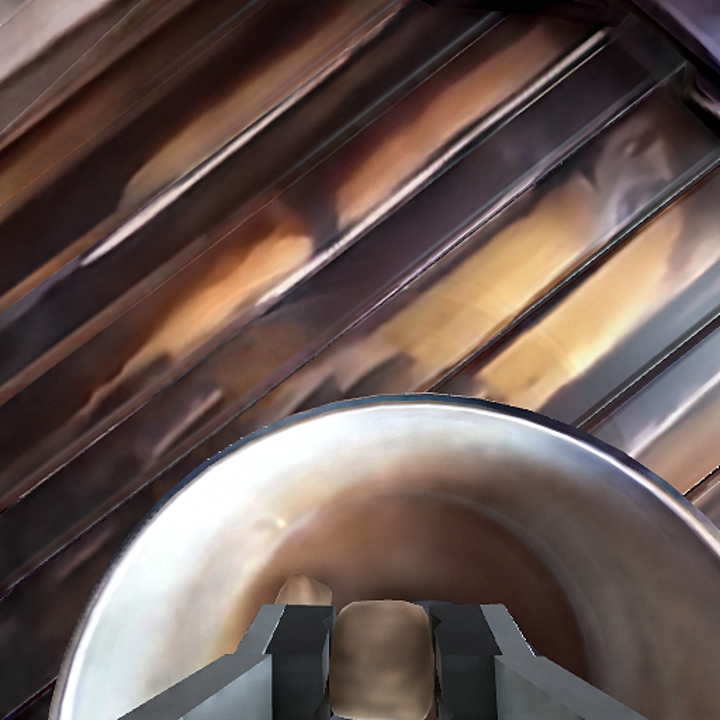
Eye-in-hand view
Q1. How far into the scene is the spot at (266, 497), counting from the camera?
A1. 12.4 centimeters

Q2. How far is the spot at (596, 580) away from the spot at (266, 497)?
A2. 11.1 centimeters

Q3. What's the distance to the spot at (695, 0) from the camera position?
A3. 14.6 centimeters

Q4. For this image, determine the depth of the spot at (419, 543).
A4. 13.1 centimeters

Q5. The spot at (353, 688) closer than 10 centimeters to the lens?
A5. yes

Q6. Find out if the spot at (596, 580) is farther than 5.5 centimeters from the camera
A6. yes

